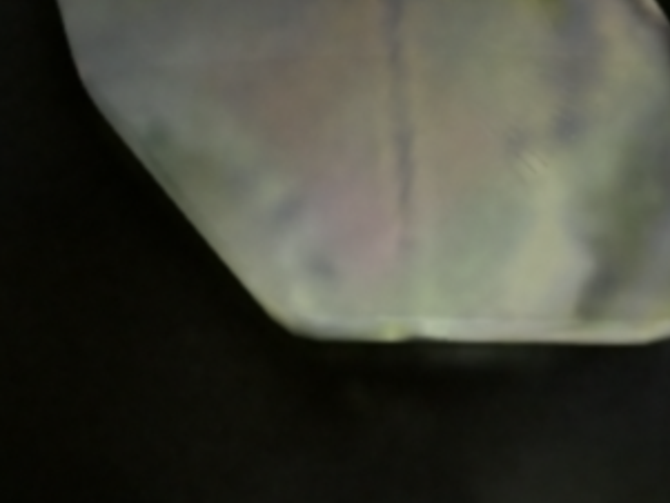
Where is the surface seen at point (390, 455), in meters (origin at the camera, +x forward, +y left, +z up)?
(0.200, -0.008, -0.030)

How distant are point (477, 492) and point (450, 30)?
0.068m

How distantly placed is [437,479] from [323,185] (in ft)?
0.150

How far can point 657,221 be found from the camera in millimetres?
200

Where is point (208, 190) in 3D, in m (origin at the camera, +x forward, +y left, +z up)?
(0.203, 0.019, 0.009)

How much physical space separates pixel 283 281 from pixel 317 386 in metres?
0.018

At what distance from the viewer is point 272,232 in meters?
0.200

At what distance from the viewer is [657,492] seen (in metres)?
0.197

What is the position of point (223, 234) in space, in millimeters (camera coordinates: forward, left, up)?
(201, 16, 2)

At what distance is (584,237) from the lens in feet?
0.651

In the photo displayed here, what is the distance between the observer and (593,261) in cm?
19.7

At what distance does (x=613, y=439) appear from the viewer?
200 millimetres

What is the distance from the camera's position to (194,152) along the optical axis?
205mm

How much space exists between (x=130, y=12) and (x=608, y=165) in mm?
76

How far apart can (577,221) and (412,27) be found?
0.125 ft

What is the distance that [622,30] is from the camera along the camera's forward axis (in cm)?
21.1

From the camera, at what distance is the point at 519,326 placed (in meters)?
0.197
